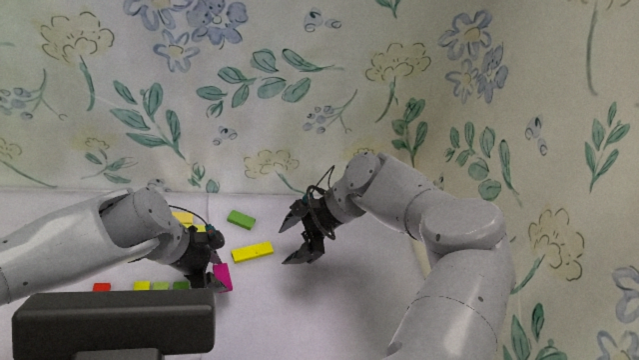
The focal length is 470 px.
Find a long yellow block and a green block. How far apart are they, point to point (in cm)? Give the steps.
Long yellow block: at (260, 252), depth ≈ 104.5 cm
Green block: at (238, 220), depth ≈ 109.2 cm
Gap in the image plane ≈ 8.8 cm
Depth gap = 109.2 - 104.5 = 4.7 cm
Distance = √(gap in the image plane² + depth gap²) = √(8.8² + 4.7²) = 10.0 cm
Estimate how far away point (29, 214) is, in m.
1.02
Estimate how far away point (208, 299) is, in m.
0.29
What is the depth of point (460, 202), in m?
0.59
